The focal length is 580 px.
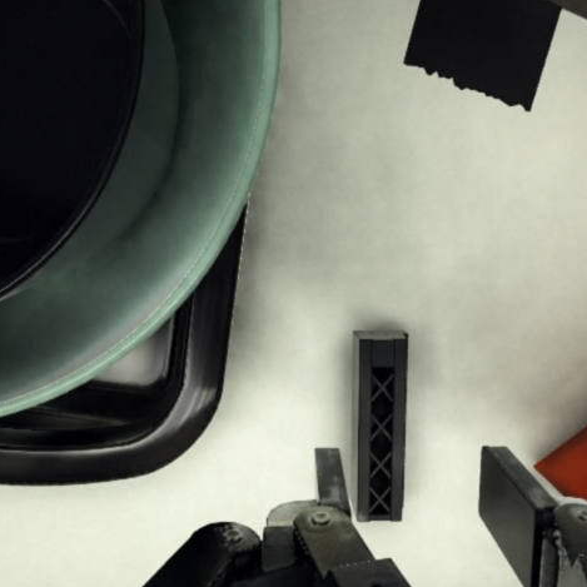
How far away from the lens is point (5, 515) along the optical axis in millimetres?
217

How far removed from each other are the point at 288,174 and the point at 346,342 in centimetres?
6.3

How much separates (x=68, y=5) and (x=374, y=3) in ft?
0.31

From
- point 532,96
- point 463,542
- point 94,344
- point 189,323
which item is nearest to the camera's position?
point 94,344

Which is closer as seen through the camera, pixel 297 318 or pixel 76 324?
pixel 76 324

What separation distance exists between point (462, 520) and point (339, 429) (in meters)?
0.06

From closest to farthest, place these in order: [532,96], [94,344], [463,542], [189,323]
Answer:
[94,344]
[189,323]
[532,96]
[463,542]

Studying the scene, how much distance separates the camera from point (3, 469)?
185mm

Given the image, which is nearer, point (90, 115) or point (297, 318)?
point (90, 115)

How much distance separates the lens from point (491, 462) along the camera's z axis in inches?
6.09

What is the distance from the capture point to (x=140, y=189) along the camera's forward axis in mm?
146

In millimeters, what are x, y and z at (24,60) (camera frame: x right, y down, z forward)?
(-80, -69, 179)

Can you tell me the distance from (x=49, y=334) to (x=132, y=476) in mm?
58

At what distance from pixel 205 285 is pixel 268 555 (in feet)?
0.28

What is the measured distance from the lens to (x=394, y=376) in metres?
0.20

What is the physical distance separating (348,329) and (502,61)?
4.10 inches

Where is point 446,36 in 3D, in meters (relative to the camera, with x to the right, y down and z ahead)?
(0.051, -0.085, 0.199)

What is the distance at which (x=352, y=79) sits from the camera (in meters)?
0.20

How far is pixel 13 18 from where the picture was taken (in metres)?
0.18

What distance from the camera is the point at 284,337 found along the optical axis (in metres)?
0.21

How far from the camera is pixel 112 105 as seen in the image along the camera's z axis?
181 mm

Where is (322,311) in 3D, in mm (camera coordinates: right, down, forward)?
(10, 6, 210)

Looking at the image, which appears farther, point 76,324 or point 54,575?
point 54,575
